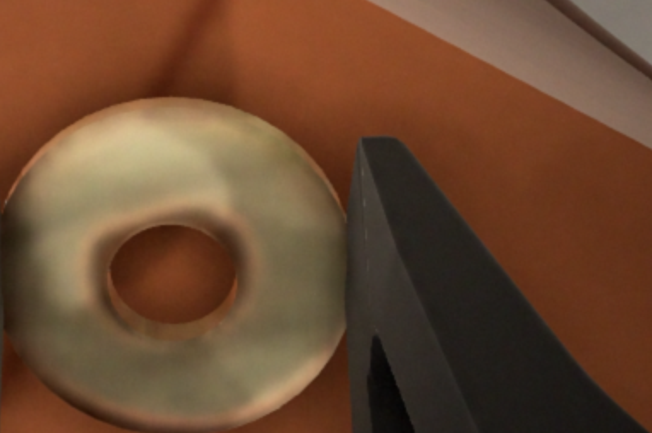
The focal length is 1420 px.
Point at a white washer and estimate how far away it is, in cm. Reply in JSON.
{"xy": [243, 164], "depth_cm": 11.1}
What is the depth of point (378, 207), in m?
0.099
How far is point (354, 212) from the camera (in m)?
0.110
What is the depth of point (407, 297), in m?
0.089
